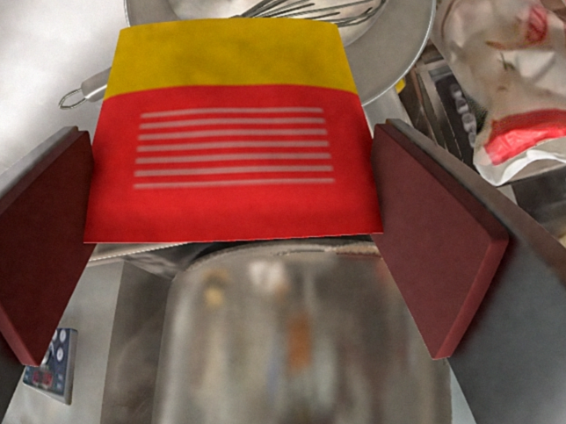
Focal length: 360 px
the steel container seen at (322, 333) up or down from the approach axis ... down
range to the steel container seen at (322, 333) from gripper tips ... 17.3 cm
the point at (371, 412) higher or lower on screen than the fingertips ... lower
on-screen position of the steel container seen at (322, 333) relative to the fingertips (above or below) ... below
